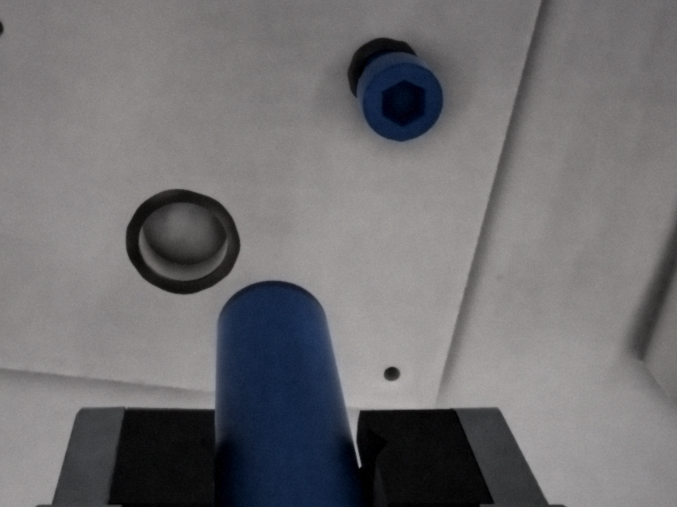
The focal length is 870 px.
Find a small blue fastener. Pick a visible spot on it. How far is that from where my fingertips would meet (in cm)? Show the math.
Where the fingertips would meet: at (284, 450), depth ≈ 9.8 cm
Small blue fastener: at (411, 105), depth ≈ 14.0 cm
Forward = object depth − fingertip depth = 14.0 − 9.8 = 4.2 cm
Right of the fingertips ≈ 2.3 cm
Down from the fingertips ≈ -4.4 cm
Straight-line distance = √(forward² + right² + down²) = √(4.2² + 2.3² + (-4.4)²) = 6.5 cm
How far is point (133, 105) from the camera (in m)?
0.156
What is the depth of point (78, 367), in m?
0.178
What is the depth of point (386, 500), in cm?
7.8
